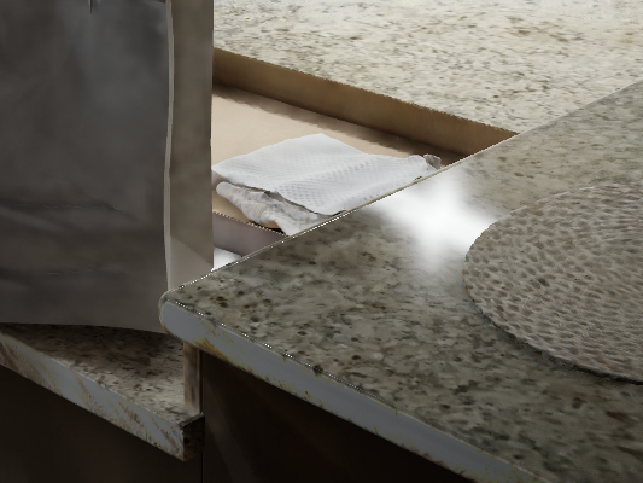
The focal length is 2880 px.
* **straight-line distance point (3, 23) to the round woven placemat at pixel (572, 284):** 0.5 metres
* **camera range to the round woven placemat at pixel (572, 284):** 2.4 metres
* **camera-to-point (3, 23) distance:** 2.5 metres
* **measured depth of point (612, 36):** 3.2 metres
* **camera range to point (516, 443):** 2.2 metres
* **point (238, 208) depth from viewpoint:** 2.8 metres
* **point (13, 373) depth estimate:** 2.6 metres
